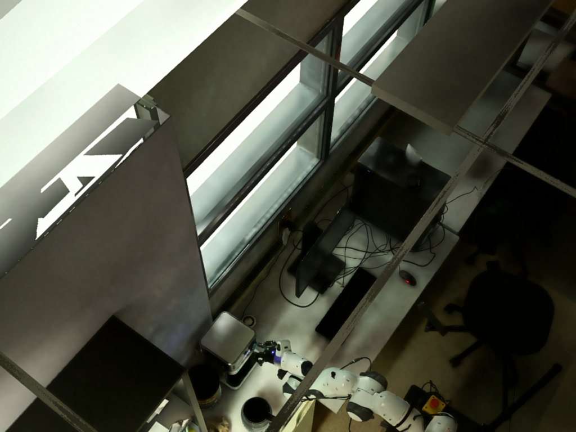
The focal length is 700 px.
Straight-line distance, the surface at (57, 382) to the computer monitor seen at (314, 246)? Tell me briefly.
Close to 1.47 m.
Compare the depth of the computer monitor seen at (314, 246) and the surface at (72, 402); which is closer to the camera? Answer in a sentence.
The surface at (72, 402) is nearer the lens.
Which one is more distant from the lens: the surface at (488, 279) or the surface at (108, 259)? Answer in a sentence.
The surface at (488, 279) lies farther out.
